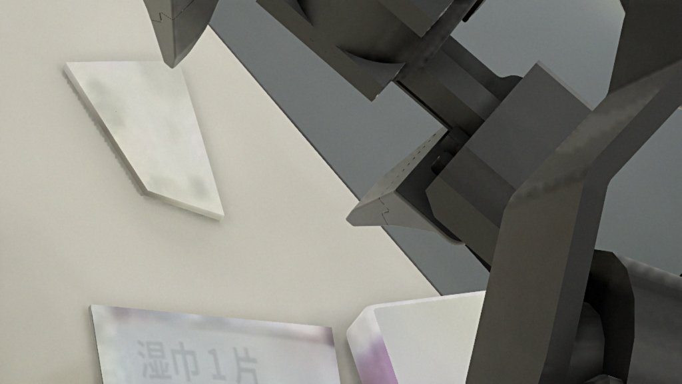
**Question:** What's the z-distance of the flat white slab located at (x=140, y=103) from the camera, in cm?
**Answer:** 99.9 cm

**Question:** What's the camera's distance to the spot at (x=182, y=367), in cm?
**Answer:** 92.6 cm

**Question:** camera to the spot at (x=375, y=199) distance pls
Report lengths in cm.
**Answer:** 84.1 cm

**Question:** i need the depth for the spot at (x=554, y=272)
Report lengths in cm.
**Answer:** 48.5 cm

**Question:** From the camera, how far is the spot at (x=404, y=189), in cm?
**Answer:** 81.8 cm

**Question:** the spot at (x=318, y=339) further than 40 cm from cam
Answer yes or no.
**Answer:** yes

